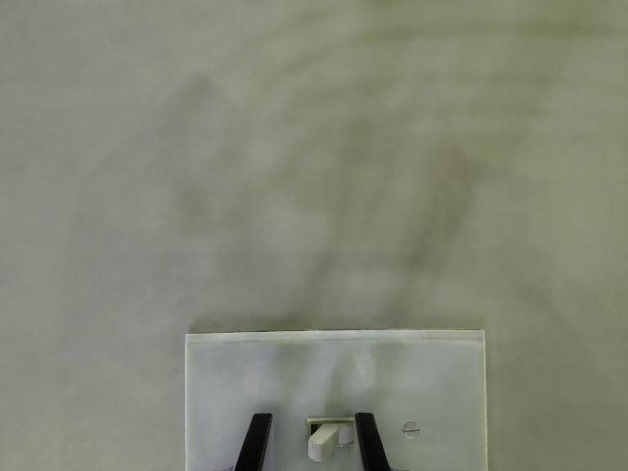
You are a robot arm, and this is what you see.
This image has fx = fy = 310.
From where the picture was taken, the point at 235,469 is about 89 millimetres away.
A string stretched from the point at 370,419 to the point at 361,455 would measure 19 millimetres.
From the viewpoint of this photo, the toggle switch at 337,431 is 124 millimetres away.
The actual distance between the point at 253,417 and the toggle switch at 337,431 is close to 34 millimetres.
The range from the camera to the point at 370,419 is 115 millimetres.
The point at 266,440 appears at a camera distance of 103 millimetres.
